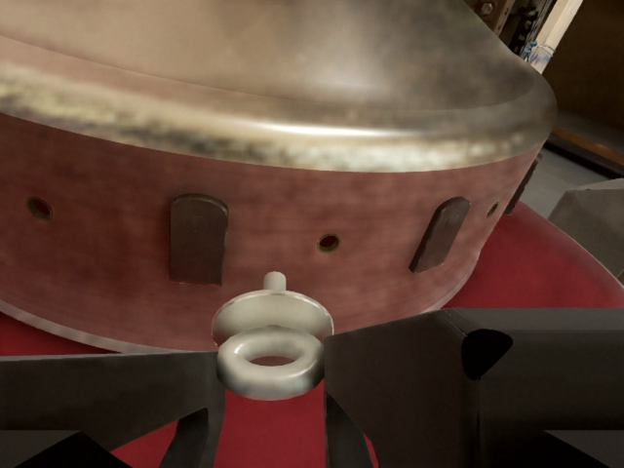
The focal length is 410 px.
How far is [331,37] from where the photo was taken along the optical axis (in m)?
0.13

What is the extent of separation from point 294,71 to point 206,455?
97 millimetres

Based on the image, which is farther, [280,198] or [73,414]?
[280,198]

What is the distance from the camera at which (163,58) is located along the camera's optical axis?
0.11m

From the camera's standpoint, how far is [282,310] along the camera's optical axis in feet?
0.28

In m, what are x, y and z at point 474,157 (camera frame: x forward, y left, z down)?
(0.128, -0.051, -0.024)

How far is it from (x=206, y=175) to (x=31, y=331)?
0.10 metres

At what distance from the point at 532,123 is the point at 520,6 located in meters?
0.77

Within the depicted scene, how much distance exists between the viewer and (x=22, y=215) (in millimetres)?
119

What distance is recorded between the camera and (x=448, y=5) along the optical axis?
173 mm

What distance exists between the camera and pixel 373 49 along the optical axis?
131mm

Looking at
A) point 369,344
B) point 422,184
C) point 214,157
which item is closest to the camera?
point 369,344

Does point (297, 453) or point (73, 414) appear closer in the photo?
point (73, 414)

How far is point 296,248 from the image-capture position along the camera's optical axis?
0.12 metres

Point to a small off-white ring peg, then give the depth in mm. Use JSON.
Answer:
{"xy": [257, 355], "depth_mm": 87}

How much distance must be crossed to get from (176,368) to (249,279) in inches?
2.68

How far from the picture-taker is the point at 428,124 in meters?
0.12

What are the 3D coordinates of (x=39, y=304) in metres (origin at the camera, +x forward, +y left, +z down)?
(0.143, 0.095, 0.025)
